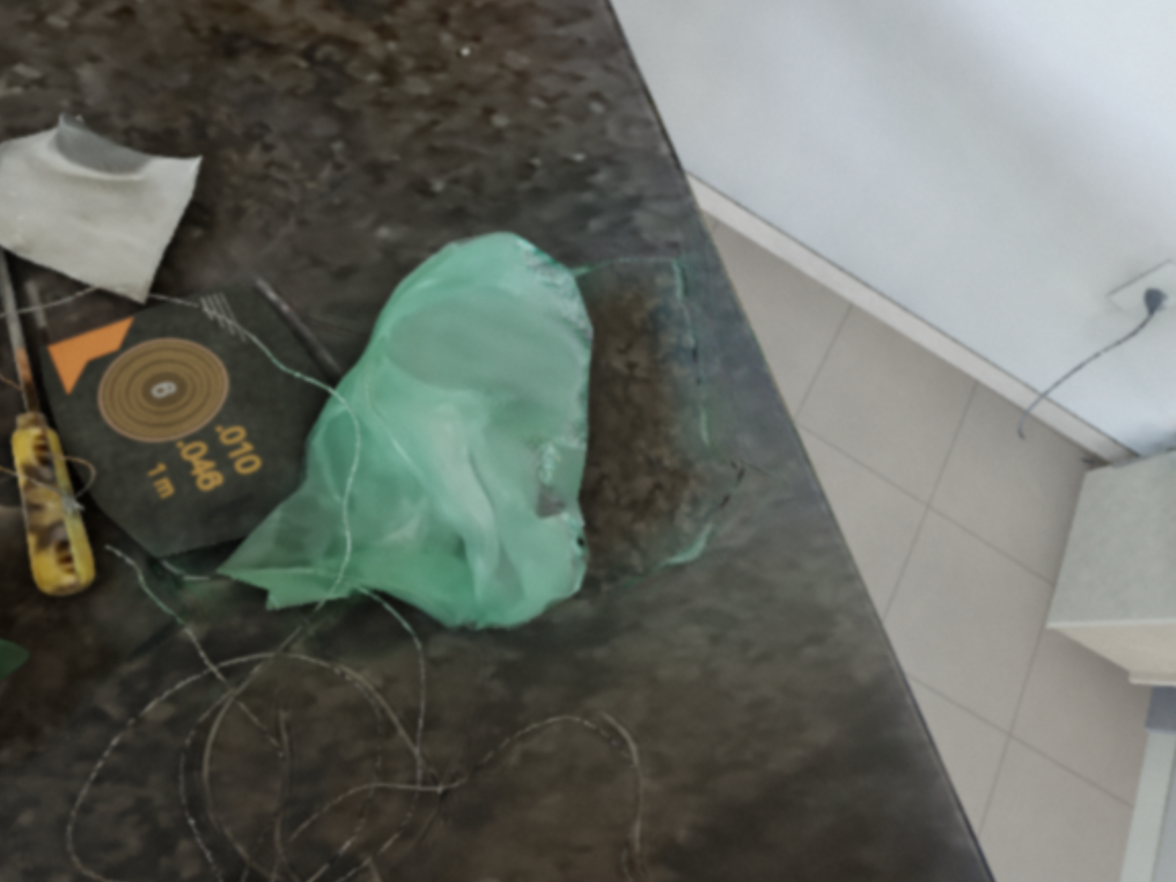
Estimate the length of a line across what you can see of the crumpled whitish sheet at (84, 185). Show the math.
Real size ≈ 7.2 cm
Opposite edges: (54, 270), (102, 135)
Apparent size = √((102 - 54)² + (270 - 135)²) = 143 px
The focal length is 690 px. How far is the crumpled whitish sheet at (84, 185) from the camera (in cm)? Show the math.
Depth = focal length · real size / apparent size = 690 · 7.2 / 143 = 34.7 cm
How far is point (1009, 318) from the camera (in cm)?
129.5
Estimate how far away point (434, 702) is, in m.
0.357
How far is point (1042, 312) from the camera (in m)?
1.248
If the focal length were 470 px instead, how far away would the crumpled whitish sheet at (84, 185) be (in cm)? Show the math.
Depth = focal length · real size / apparent size = 470 · 7.2 / 143 = 23.7 cm
